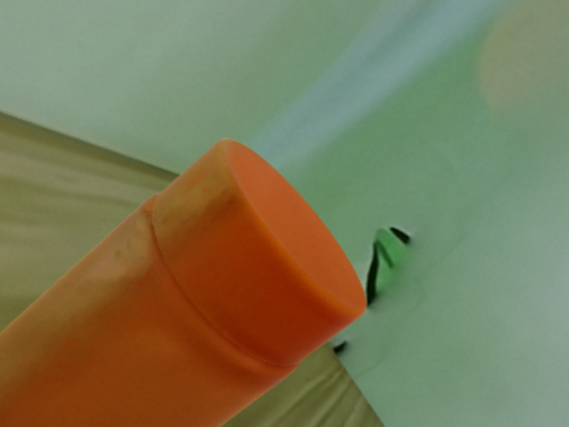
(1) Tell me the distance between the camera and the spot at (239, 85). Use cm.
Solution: 29.9
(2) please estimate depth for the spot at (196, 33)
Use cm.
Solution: 24.0
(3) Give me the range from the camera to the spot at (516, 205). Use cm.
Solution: 30.2
